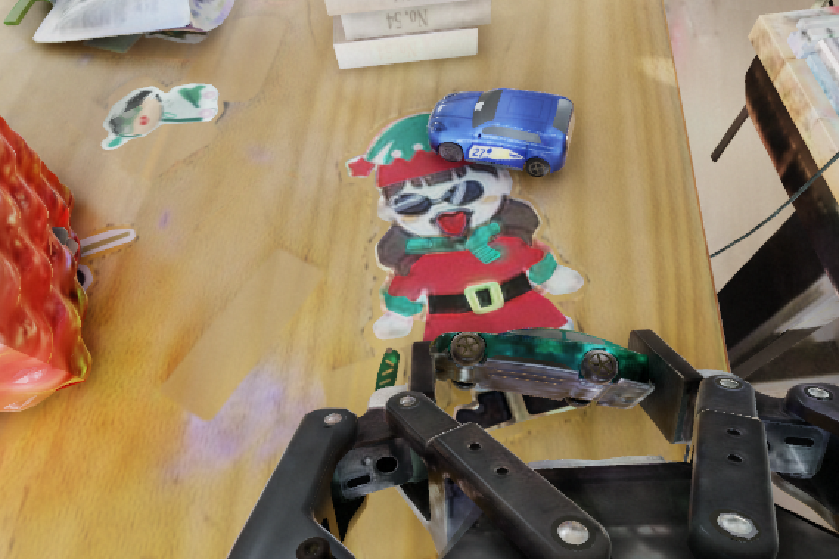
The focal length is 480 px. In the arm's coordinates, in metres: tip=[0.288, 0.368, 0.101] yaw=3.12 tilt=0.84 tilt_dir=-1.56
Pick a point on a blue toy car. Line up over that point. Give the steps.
Blue toy car: at (507, 133)
Spot straight below the gripper: (521, 367)
Offset right in the image ≈ 0.005 m, after correcting for the viewing angle (in raw pixels, the point is left of the landing spot)
Offset up in the image ≈ 0.103 m
Image right, in the arm's axes = (cos(yaw), sin(yaw)) = (cos(3.12), sin(3.12)) = (-1.000, 0.022)
Image up, in the arm's axes = (-sin(yaw), cos(yaw)) = (-0.022, -1.000)
Move = offset right · image right + offset up · image up = 0.005 · (-1.000, 0.022) + 0.103 · (-0.022, -1.000) = (-0.007, -0.103) m
New position = tip + move = (0.288, 0.368) + (-0.007, -0.103) = (0.281, 0.265) m
Distance to move = √((-0.007)² + (-0.103)²) = 0.103 m
Lined up before moving (within 0.02 m)? 0.103 ≥ 0.02, so no
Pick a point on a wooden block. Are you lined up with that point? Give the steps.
Wooden block: at (446, 12)
Spot straight below the gripper: (521, 367)
Offset right in the image ≈ -0.018 m
Offset up in the image ≈ 0.184 m
Image right, in the arm's axes = (cos(yaw), sin(yaw)) = (cos(3.12), sin(3.12)) = (-1.000, 0.022)
Image up, in the arm's axes = (-sin(yaw), cos(yaw)) = (-0.022, -1.000)
Move = offset right · image right + offset up · image up = -0.018 · (-1.000, 0.022) + 0.184 · (-0.022, -1.000) = (0.014, -0.184) m
New position = tip + move = (0.288, 0.368) + (0.014, -0.184) = (0.302, 0.184) m
Distance to move = √(0.014² + (-0.184)²) = 0.185 m
Lined up (within 0.02 m)? 0.185 ≥ 0.02, so no
